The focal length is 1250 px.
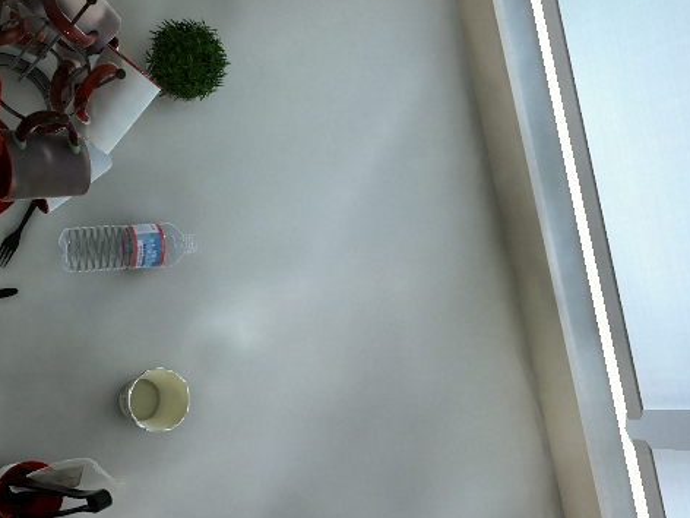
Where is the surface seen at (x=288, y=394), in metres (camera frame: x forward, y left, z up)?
(1.917, 0.087, -0.208)

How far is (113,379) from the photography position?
71.04 inches

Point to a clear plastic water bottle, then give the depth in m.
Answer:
(155, 250), 1.787 m

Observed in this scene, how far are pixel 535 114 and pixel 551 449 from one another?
56.3 centimetres

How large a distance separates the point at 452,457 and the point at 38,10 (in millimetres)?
968

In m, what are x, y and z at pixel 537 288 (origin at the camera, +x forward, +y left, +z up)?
(2.057, -0.317, -0.049)

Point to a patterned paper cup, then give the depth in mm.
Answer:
(142, 404), 1808 mm

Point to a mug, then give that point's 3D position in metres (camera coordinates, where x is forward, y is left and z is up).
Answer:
(47, 160), at (1.497, 0.357, 0.118)

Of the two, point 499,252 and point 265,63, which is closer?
point 265,63

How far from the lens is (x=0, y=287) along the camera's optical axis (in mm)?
1750

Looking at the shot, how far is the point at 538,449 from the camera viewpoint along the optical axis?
209.6 cm

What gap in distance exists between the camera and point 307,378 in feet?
6.340

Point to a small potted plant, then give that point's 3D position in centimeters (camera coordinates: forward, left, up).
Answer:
(195, 54), at (179.0, 21.5, 29.3)

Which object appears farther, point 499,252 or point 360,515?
point 499,252

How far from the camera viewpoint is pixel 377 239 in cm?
200.8

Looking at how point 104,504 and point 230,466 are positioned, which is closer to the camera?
point 104,504

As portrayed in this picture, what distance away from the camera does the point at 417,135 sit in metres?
2.058

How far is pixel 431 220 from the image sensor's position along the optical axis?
2.054m

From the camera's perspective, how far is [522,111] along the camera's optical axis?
2.025m

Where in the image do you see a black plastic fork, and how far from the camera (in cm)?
[12, 239], 175.8 cm

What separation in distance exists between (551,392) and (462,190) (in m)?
0.367

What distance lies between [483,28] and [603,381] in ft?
2.009
